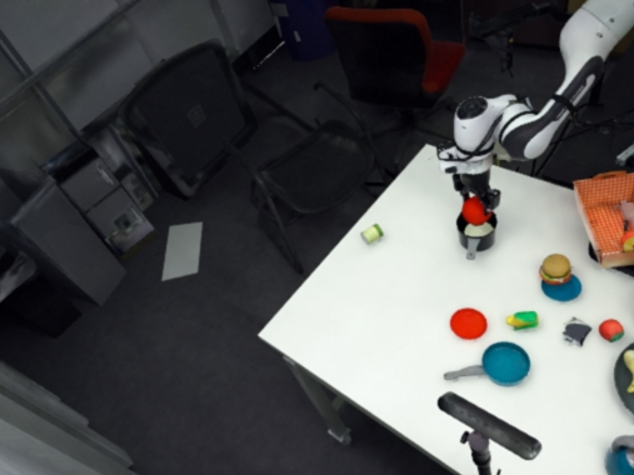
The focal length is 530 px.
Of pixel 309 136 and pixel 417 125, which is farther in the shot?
pixel 417 125

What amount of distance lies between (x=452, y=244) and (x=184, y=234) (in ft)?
6.132

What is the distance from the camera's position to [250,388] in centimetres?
231.8

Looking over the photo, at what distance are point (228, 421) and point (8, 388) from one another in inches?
35.76

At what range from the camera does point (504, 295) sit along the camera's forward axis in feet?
4.746

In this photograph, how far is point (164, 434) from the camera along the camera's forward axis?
2.278 meters

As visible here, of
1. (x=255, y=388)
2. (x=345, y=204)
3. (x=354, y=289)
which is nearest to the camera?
(x=354, y=289)

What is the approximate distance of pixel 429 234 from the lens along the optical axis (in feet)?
5.399

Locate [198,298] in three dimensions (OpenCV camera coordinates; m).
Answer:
(-0.616, 0.315, 2.727)

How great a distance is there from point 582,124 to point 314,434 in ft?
4.912

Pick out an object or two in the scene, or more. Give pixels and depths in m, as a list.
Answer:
- small blue plate [569,286]: 1.412 m
- blue frying pan [510,371]: 1.304 m
- red round toy [470,206]: 1.448 m
- black office chair [198,113]: 2.735 m

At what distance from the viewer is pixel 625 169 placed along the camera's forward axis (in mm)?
1655

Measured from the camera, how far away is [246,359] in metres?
2.418

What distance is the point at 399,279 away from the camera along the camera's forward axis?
1.566 meters

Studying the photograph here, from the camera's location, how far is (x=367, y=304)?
153.8 cm

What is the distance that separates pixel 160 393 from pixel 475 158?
72.02 inches

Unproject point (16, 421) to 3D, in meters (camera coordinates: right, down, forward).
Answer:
(-0.784, 0.482, 1.360)

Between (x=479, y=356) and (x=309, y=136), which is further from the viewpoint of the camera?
(x=309, y=136)
